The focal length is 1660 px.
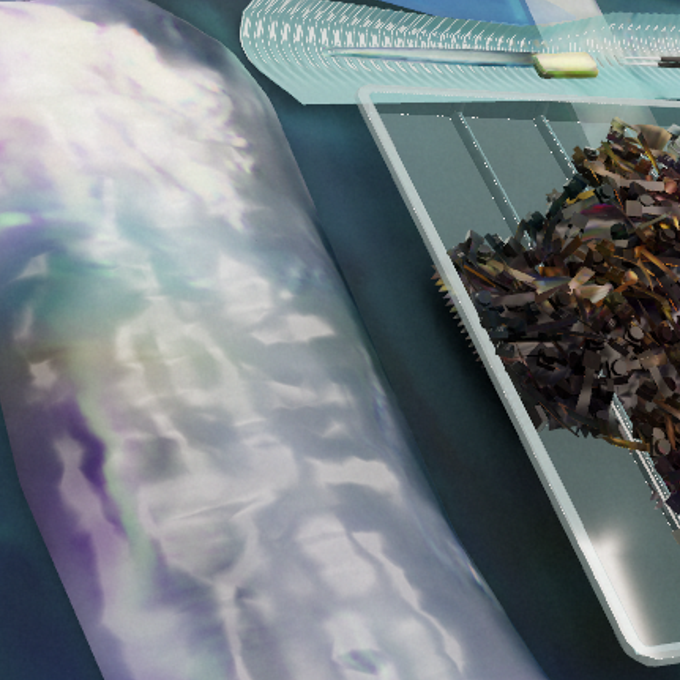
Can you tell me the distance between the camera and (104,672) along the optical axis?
533mm

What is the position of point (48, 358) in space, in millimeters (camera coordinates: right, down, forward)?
(-105, 7, 608)

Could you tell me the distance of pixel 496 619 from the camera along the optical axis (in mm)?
576

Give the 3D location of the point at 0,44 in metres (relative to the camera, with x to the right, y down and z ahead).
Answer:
(-0.146, -0.128, 0.724)

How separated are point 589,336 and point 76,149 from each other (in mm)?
224

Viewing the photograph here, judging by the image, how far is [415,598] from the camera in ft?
1.854

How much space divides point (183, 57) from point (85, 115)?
70 millimetres

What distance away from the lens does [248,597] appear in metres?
0.548

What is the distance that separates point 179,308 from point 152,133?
10.5 cm

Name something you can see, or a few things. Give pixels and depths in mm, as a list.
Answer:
- clear plastic bag (209, 609): 542 mm

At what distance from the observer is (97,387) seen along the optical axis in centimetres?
60.0

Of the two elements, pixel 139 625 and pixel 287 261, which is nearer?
pixel 139 625

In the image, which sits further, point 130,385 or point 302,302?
point 302,302

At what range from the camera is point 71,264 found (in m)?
0.641

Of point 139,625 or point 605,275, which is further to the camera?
point 605,275

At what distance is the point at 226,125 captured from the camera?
28.58 inches

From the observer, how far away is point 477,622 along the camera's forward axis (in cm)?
56.7
